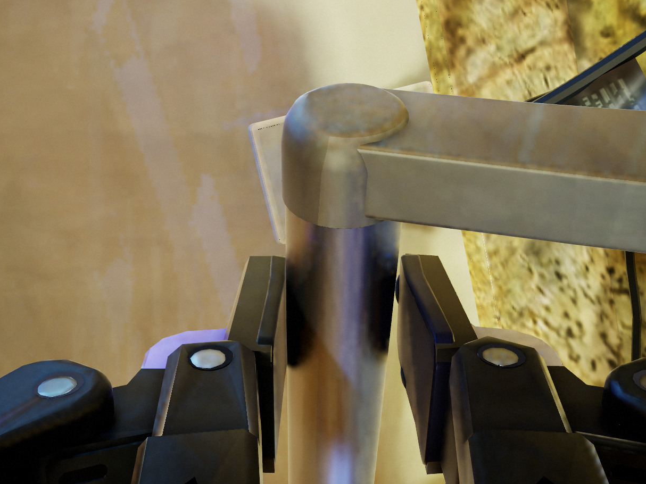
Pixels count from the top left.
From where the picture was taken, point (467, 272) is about 464 mm away.
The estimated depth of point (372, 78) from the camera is 422 mm.
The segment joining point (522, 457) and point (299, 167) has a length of 54 mm.
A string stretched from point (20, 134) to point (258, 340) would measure 276 mm.
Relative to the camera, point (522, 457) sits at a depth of 67 mm.
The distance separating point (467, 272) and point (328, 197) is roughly 370 mm.
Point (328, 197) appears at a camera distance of 106 mm.
